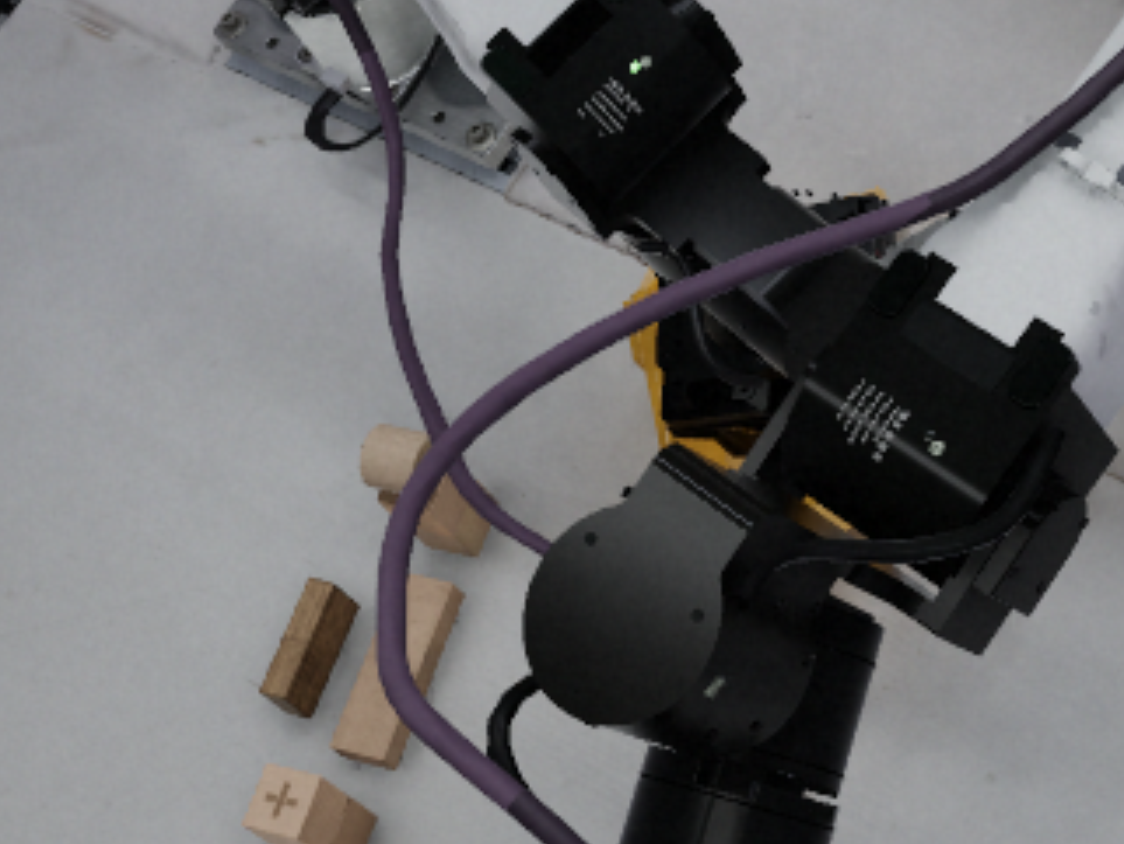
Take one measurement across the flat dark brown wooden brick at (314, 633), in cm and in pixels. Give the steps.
Real size ≈ 6.3 cm
Edges: (282, 710), (336, 585)
Apparent size = √((336 − 282)² + (710 − 585)²) = 136 px
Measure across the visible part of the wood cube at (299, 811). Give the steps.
Real size ≈ 3.9 cm
Edges: (256, 794), (336, 826)
Apparent size = √((336 − 256)² + (826 − 794)²) = 86 px
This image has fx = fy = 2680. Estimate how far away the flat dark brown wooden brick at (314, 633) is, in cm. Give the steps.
Depth = focal length × real size / apparent size = 2680 × 6.3 / 136 = 124.1 cm
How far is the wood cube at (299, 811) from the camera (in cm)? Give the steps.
Depth = focal length × real size / apparent size = 2680 × 3.9 / 86 = 121.5 cm
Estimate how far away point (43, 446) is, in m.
1.393
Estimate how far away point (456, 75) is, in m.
1.403
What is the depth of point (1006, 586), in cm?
73.0
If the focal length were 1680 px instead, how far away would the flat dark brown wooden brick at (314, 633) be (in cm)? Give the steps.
Depth = focal length × real size / apparent size = 1680 × 6.3 / 136 = 77.8 cm
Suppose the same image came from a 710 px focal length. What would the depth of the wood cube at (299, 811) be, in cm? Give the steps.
Depth = focal length × real size / apparent size = 710 × 3.9 / 86 = 32.2 cm
